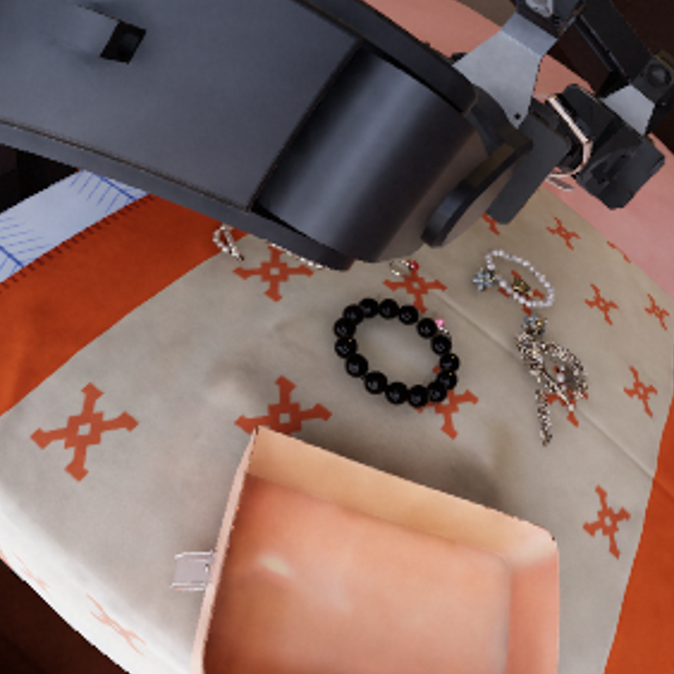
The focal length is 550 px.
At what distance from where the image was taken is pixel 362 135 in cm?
15.6

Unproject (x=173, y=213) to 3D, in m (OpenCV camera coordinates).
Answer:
(-0.122, -0.097, 0.401)

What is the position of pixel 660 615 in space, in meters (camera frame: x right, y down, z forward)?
(0.247, 0.195, 0.323)

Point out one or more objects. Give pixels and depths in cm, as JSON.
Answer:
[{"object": "orange-pink tray", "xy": [405, 581], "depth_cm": 27.5}, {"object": "black bead bracelet", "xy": [440, 347], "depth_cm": 38.6}]

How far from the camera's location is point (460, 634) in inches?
10.42

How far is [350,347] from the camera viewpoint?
35.3cm

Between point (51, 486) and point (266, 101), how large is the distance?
212 mm

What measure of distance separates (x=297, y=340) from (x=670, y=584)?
1.125 ft

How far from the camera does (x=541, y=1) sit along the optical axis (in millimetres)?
213

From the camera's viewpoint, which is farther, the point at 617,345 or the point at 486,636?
the point at 617,345

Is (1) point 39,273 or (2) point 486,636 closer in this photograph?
(2) point 486,636

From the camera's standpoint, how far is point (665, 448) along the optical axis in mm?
445

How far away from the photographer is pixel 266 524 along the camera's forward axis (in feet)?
0.890

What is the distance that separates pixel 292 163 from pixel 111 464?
0.610 feet

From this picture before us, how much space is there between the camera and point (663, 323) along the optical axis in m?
0.595

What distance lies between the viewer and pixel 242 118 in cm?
14.1

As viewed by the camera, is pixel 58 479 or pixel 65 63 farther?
pixel 58 479

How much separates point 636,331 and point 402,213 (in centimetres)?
48.6
